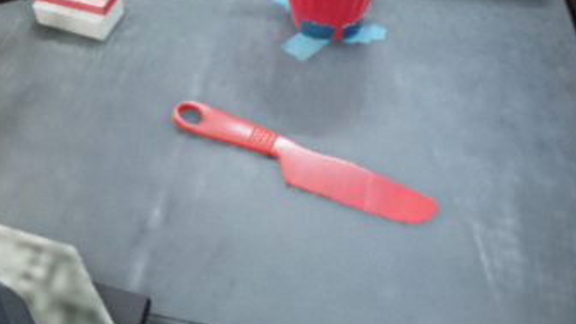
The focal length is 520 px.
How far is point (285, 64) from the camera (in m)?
0.404
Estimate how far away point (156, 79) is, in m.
0.399
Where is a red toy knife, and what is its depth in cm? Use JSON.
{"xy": [374, 192], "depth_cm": 32.9}
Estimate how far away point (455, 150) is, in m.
0.349
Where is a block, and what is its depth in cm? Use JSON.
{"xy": [78, 19], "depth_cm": 41.7}
